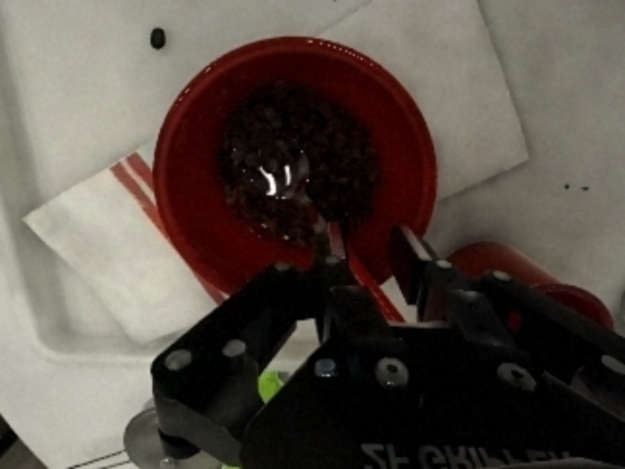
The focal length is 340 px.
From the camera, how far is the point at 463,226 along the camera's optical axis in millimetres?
271

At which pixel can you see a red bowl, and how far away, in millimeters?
[301,60], 177 millimeters

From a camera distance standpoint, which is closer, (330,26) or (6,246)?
(330,26)

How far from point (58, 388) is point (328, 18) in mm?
411

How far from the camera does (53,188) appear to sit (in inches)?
9.96

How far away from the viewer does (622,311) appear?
0.990ft

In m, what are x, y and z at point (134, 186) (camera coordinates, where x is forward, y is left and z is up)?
(0.244, 0.131, 0.036)

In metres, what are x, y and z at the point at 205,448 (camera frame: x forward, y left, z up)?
(0.079, 0.024, -0.048)

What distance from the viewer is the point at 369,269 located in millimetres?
226

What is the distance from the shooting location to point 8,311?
0.995 ft

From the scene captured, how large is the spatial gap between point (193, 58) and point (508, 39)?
208mm

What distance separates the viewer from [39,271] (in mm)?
266

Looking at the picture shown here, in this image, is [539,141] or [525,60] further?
[539,141]

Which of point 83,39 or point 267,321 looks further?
point 83,39

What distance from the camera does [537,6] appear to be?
21.1 centimetres

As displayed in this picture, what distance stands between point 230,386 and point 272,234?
174 millimetres

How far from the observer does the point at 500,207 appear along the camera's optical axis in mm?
265

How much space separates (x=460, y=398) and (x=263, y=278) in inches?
2.52
